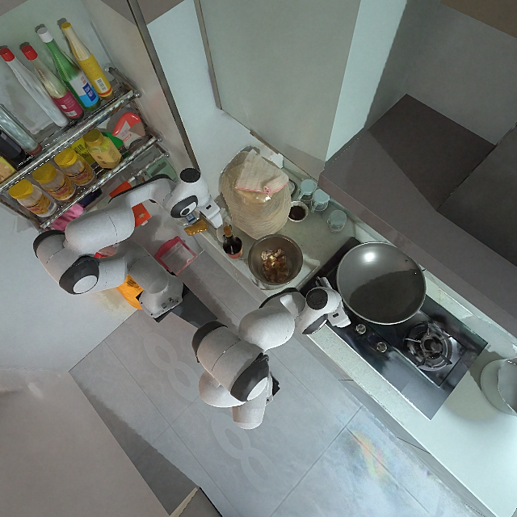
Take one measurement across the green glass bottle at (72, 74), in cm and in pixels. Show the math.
True size ≈ 6.5 cm
Edge pixels: (63, 81), (81, 68)
Apparent size = √((81 − 63)² + (81 − 68)²) = 22 px
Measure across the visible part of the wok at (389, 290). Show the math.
True size ≈ 35.4 cm
Edge pixels: (344, 256), (417, 311)
Apparent size = √((417 − 344)² + (311 − 256)²) = 91 px
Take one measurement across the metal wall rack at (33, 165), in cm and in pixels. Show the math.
True size ≈ 58.2 cm
Edge pixels: (31, 223), (139, 109)
Apparent size = √((139 − 31)² + (223 − 109)²) = 157 px
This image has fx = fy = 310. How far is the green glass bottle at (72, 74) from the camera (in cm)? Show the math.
Depth = focal length × true size ÷ apparent size = 310 × 6.5 ÷ 22 = 91.6 cm
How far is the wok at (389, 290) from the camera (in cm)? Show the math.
Depth = focal length × true size ÷ apparent size = 310 × 35.4 ÷ 91 = 120.6 cm
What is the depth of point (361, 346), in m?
1.389
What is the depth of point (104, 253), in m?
1.504
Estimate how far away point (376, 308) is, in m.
1.301
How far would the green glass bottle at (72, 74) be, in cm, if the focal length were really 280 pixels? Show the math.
Depth = focal length × true size ÷ apparent size = 280 × 6.5 ÷ 22 = 82.7 cm
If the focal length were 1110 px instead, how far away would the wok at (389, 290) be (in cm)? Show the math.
Depth = focal length × true size ÷ apparent size = 1110 × 35.4 ÷ 91 = 431.8 cm
